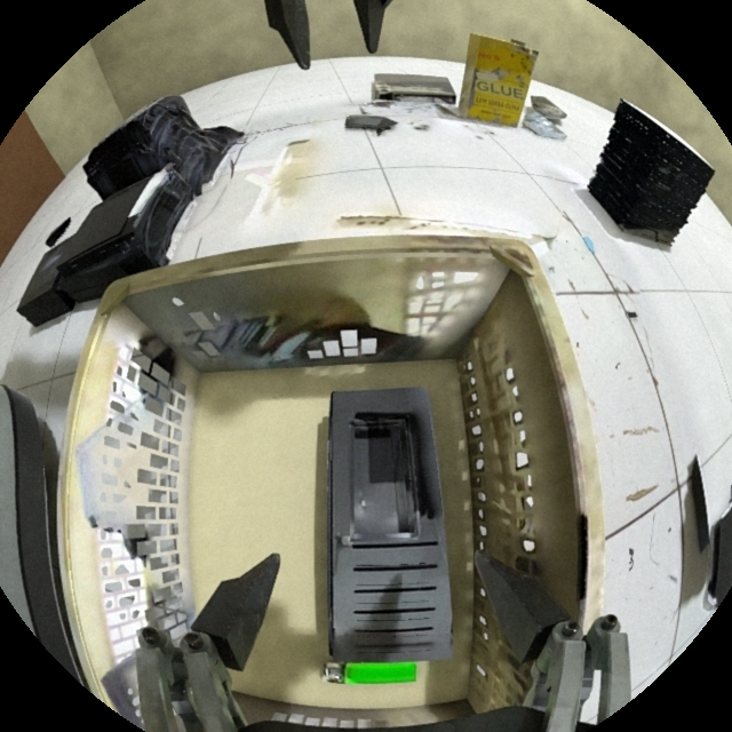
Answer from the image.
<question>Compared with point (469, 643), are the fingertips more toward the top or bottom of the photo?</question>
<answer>Top.</answer>
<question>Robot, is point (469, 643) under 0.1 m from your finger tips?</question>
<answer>Nope.</answer>
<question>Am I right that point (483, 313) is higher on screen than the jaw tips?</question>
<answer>Yep.</answer>
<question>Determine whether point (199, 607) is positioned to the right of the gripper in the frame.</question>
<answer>Nope.</answer>
